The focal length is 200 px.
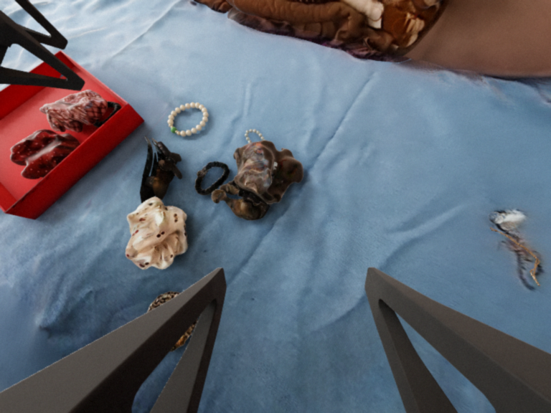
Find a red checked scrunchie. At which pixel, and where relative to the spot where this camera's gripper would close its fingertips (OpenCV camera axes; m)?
[74, 116], offset (-0.331, -0.181, 0.212)

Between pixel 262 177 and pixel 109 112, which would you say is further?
pixel 109 112

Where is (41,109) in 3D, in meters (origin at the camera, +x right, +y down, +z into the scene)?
(-0.370, -0.154, 0.312)

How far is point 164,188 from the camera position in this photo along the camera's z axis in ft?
0.972

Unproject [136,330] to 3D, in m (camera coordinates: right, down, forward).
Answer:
(-0.037, 0.033, 0.053)

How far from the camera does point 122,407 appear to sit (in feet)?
0.139

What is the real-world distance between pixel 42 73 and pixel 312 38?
53.0 cm

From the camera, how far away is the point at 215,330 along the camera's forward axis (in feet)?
0.298

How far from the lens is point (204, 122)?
33.9cm

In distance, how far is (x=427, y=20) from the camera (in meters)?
0.311

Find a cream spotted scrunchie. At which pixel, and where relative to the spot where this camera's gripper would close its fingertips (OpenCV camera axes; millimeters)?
(151, 226), offset (-150, -14, 120)

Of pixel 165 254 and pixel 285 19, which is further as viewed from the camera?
pixel 285 19

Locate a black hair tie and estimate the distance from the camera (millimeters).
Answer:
(205, 170), 305 millimeters

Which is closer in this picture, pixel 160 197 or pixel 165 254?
pixel 165 254

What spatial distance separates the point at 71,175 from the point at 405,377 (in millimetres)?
455

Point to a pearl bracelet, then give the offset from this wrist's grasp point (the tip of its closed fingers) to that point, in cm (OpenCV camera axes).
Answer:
(171,119), offset (-19.3, -19.0, 24.3)

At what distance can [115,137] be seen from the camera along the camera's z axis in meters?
0.334

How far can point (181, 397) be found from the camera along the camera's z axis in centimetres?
7.0

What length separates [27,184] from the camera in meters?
0.322

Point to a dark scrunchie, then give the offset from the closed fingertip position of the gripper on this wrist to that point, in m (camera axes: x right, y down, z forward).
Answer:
(264,174), offset (-0.022, -0.073, 0.116)

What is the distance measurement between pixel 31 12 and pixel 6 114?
0.262 metres

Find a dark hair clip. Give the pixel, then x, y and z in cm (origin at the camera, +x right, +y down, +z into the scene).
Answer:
[160, 175], at (-16.7, -4.5, 28.6)

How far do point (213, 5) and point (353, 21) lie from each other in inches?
12.99
